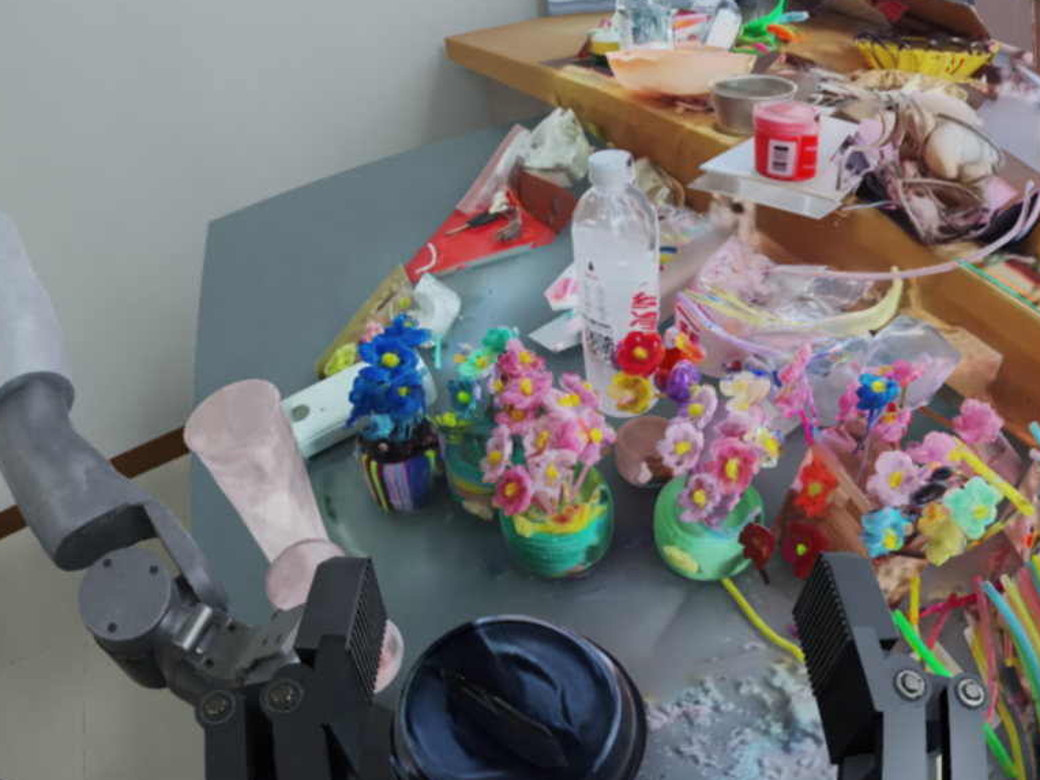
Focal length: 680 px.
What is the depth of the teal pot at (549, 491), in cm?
45.7
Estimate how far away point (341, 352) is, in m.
0.639
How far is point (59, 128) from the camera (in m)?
1.134
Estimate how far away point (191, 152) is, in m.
1.324
